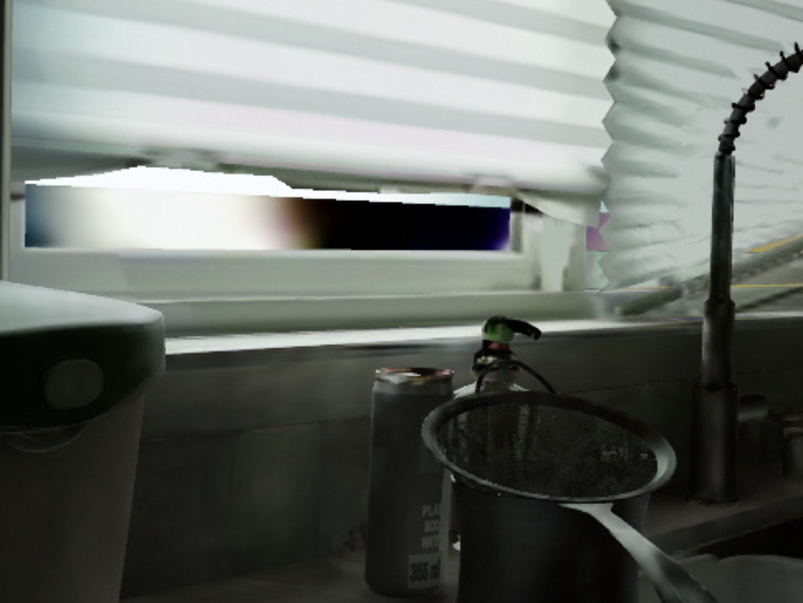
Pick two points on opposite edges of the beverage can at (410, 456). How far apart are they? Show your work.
Actual size ≈ 15.9 cm
Edges: (404, 597), (414, 367)
Size in the image = √((414 − 404)² + (597 − 367)²) = 230 px
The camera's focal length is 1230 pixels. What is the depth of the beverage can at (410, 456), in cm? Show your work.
Distance = focal length × actual size ÷ size in the image = 1230 × 15.9 ÷ 230 = 85.0 cm
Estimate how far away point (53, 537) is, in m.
0.467
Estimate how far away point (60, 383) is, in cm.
43.7
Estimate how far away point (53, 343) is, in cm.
43.7
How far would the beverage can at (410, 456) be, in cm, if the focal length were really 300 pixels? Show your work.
Distance = focal length × actual size ÷ size in the image = 300 × 15.9 ÷ 230 = 20.7 cm
